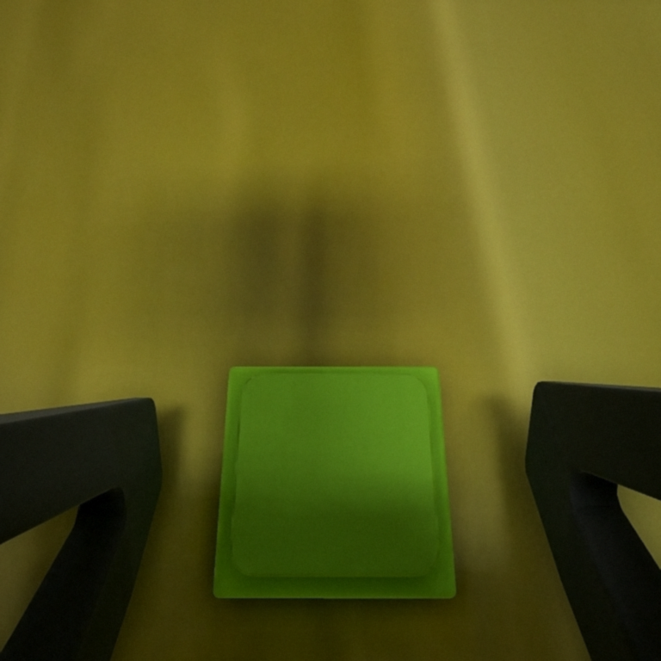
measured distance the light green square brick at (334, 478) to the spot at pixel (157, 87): 10.4 centimeters
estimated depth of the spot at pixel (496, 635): 8.7 centimeters
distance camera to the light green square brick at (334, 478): 7.3 centimeters
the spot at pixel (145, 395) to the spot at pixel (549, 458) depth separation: 2.9 centimeters
